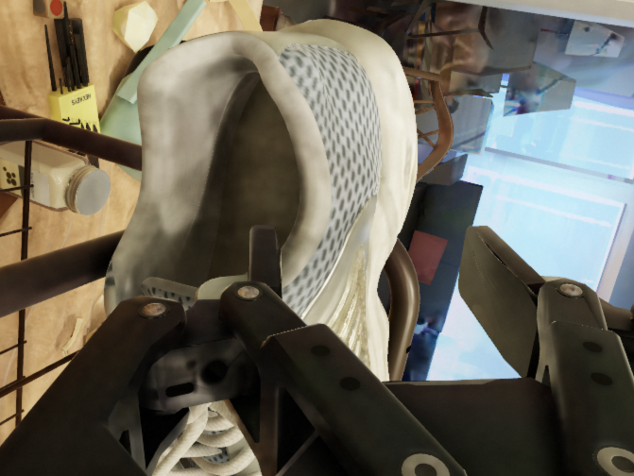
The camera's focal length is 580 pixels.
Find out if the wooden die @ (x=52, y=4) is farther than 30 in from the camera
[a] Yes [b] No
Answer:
b
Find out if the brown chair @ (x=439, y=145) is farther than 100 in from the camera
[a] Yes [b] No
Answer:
b
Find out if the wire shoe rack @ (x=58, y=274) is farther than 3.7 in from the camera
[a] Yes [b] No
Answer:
a
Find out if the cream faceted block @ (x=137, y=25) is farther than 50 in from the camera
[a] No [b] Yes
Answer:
a
